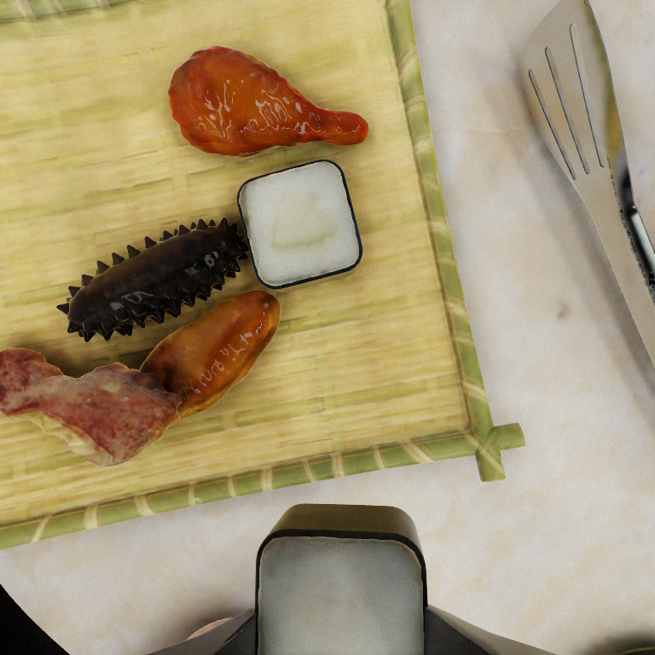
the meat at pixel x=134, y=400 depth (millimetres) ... 137
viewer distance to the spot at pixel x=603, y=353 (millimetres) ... 181
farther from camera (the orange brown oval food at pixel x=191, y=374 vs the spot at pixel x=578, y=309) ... spot at pixel x=578, y=309
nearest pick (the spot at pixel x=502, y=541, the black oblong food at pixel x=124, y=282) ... black oblong food at pixel x=124, y=282
